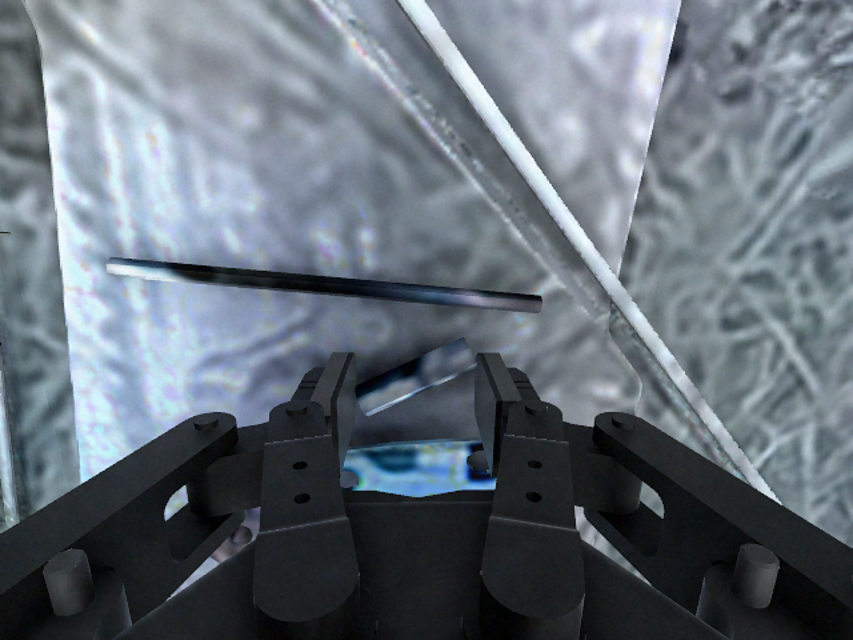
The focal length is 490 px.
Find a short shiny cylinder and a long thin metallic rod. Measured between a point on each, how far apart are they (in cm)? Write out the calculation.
Short shiny cylinder: pixel (432, 372), depth ≈ 15.2 cm
Long thin metallic rod: pixel (116, 271), depth ≈ 14.6 cm
Difference across the image ≈ 9.9 cm
Depth difference = 15.2 - 14.6 = 0.6 cm
Straight-line distance = √(difference across the image² + depth difference²) = √(9.9² + 0.6²) = 9.9 cm
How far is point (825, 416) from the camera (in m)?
0.207
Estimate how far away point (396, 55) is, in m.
0.136
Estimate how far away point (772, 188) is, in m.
0.178
